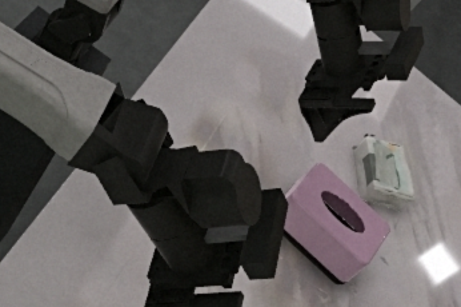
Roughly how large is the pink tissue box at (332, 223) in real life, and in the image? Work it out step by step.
True size ≈ 16.6 cm
Edges: (292, 185), (371, 259)
Apparent size = √((371 - 292)² + (259 - 185)²) = 108 px
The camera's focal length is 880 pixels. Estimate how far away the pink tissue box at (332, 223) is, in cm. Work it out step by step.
Depth = focal length · true size / apparent size = 880 · 16.6 / 108 = 135.3 cm
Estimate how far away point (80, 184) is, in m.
1.25
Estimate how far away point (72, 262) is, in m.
1.18
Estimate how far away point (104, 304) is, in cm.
116.9
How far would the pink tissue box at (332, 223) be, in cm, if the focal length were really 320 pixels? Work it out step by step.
Depth = focal length · true size / apparent size = 320 · 16.6 / 108 = 49.2 cm
